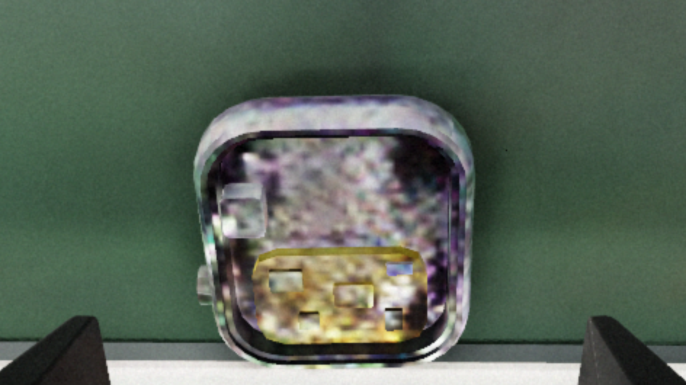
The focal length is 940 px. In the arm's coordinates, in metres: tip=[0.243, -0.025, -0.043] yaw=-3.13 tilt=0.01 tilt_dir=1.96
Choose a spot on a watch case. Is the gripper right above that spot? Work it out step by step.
Watch case: at (287, 180)
Where the gripper would land: (347, 240)
Gap right in the image ~ -0.009 m
Gap up in the image ~ 0.010 m
Image right, in the arm's axes = (cos(yaw), sin(yaw)) = (cos(-3.13), sin(-3.13)) = (-1.000, -0.012)
Image up, in the arm's axes = (-sin(yaw), cos(yaw)) = (0.012, -1.000)
Move = gap right * image right + gap up * image up = -0.009 * (-1.000, -0.012) + 0.010 * (0.012, -1.000) = (0.009, -0.010) m
Goal = tip + move = (0.243, -0.025) + (0.009, -0.010) = (0.252, -0.035) m
Length of the move = sqrt(0.009**2 + (-0.010)**2) = 0.013 m
Lined up (within 0.02 m)? 0.013 < 0.02, so yes
